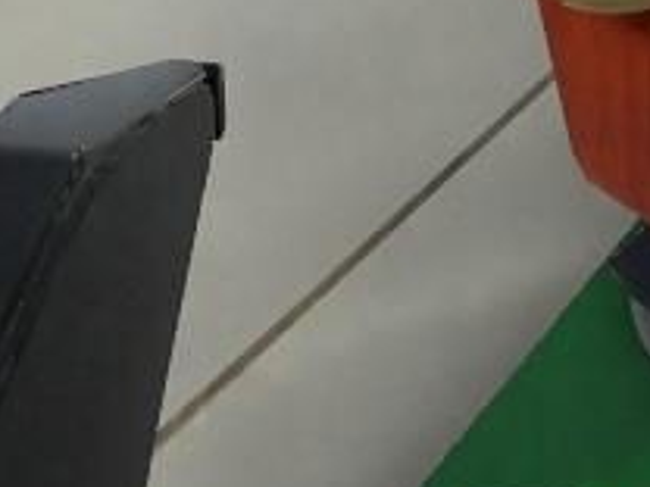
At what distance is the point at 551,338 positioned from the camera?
0.616ft

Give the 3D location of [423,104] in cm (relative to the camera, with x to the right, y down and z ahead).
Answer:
(1.6, -2.3, 24.2)

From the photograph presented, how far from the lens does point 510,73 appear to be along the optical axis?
23.7cm

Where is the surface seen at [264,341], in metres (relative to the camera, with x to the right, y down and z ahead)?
(-0.009, 0.015, 0.226)

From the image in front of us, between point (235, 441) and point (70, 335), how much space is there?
14.6 cm

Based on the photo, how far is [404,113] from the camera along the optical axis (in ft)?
0.797

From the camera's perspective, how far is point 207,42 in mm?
284

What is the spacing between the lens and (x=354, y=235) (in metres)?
0.230

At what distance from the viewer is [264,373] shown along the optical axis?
0.727 ft

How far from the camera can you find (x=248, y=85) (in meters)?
0.269

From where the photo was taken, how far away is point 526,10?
0.245 meters

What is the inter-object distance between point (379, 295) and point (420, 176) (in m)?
0.022

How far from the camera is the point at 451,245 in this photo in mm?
220

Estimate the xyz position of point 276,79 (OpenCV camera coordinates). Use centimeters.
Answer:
(-0.8, -2.9, 26.6)
